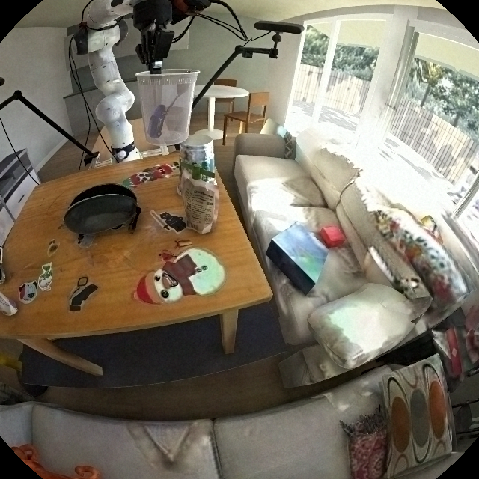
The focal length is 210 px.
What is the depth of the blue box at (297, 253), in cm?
101.8
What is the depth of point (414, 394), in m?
0.45
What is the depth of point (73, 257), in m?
0.32
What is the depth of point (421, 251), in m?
0.77
